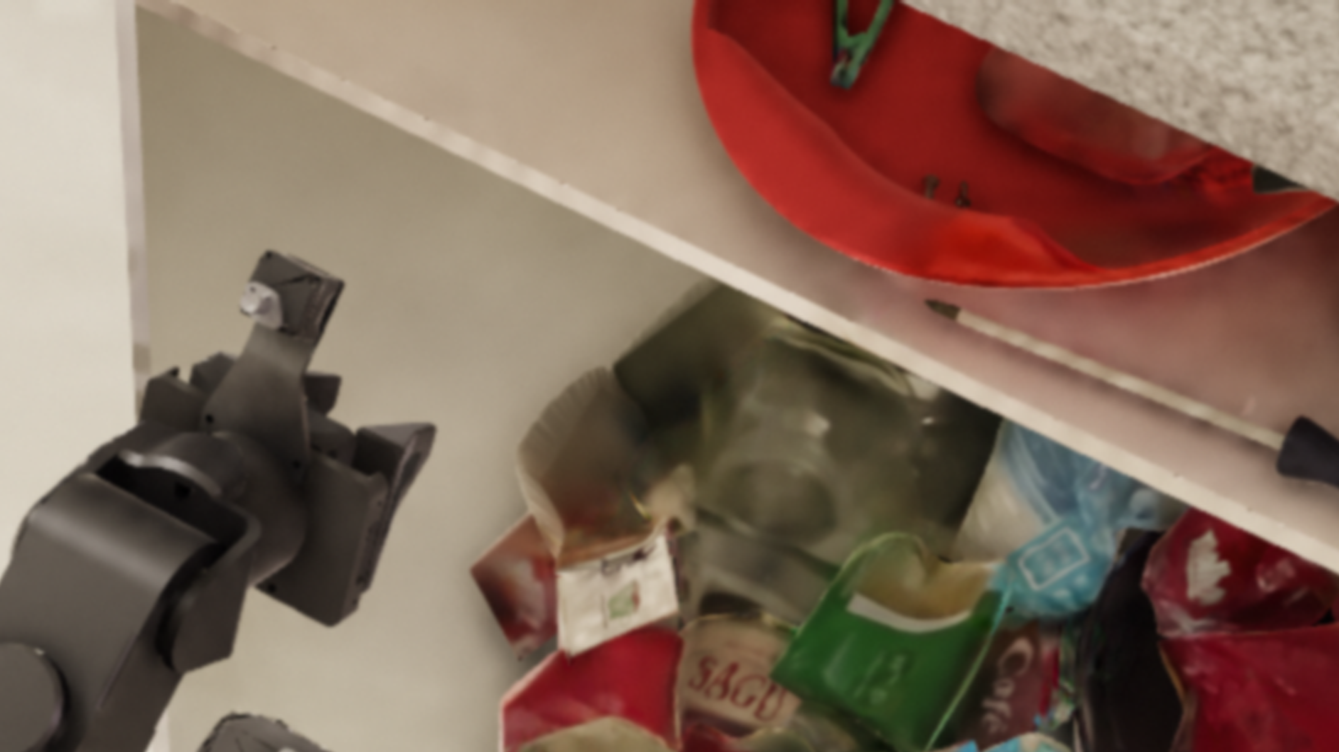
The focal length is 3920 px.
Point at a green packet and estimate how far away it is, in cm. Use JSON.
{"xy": [890, 650], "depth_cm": 186.3}
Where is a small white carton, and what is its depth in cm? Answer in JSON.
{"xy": [652, 598], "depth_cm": 186.6}
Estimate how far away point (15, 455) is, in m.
1.711
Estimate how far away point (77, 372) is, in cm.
164.0
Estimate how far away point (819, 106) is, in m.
1.678
